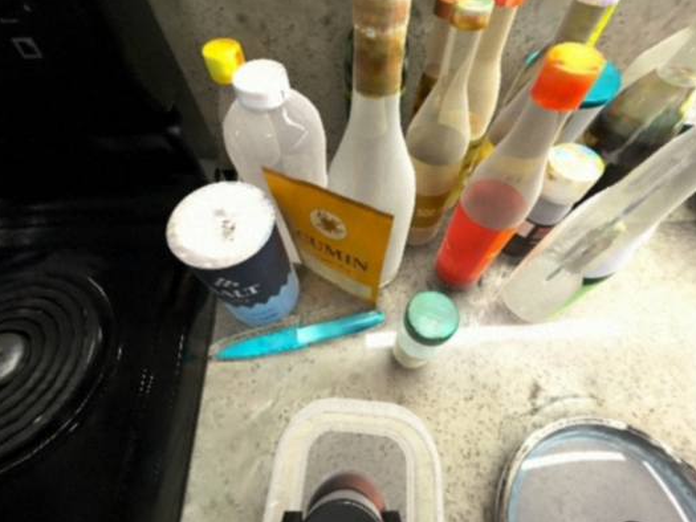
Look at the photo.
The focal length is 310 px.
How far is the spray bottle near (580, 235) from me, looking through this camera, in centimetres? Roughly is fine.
25
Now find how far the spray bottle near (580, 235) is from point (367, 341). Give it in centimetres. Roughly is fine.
22
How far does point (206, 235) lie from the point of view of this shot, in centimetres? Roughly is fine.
25
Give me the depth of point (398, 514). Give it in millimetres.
121
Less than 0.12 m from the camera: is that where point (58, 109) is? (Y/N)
N
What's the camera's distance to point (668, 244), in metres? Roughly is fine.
0.40
